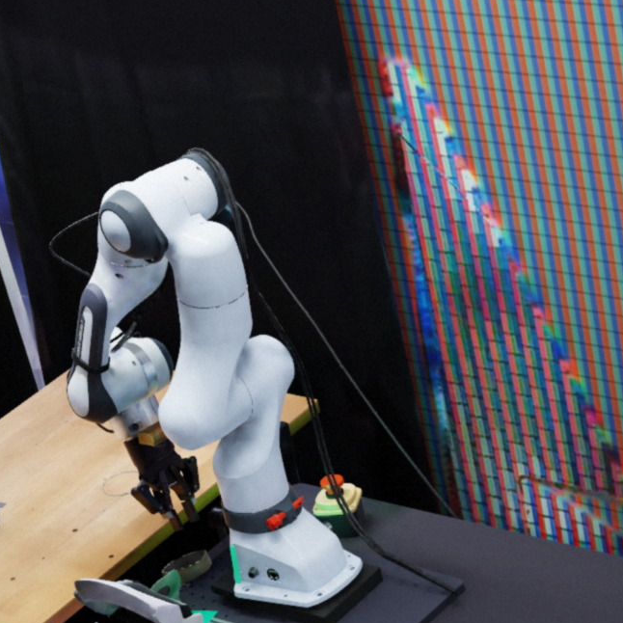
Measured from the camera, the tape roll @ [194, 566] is 4.04 m away.
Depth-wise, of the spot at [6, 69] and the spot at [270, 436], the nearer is the spot at [270, 436].
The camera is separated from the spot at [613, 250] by 4.25 m.
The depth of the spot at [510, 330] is 4.49 m.
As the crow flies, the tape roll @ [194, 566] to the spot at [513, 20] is 1.08 m.
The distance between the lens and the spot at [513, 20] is 4.14 m.
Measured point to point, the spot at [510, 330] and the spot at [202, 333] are 0.95 m apart.
